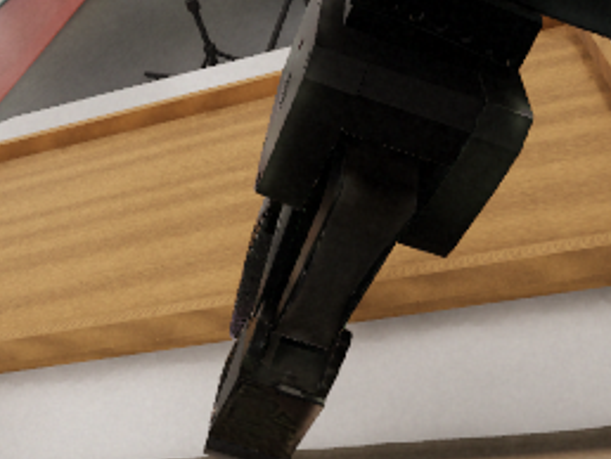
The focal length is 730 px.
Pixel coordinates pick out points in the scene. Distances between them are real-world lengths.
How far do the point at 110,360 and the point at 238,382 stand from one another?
0.217 metres

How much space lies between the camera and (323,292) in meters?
0.190

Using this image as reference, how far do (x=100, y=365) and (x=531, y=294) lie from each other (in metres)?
0.227

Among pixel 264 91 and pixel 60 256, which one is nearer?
pixel 60 256

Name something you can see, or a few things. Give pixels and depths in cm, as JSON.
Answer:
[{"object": "wooden tray wall", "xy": [453, 282], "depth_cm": 35.4}]

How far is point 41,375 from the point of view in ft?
1.338

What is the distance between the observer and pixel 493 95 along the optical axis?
17.2 centimetres

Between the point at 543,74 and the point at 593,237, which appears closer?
the point at 593,237

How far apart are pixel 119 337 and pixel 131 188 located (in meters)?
0.165

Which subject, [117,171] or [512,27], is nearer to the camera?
[512,27]

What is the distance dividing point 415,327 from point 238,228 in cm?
13.9

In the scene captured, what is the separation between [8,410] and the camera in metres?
0.393

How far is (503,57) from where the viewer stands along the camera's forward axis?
17.1 cm

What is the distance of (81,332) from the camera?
39.2 cm

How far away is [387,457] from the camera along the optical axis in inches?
12.02

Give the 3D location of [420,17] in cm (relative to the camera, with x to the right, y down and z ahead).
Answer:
(2.6, -4.9, 17.0)

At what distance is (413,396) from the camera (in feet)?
1.086

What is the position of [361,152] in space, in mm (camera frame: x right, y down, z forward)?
(13, -19, 179)
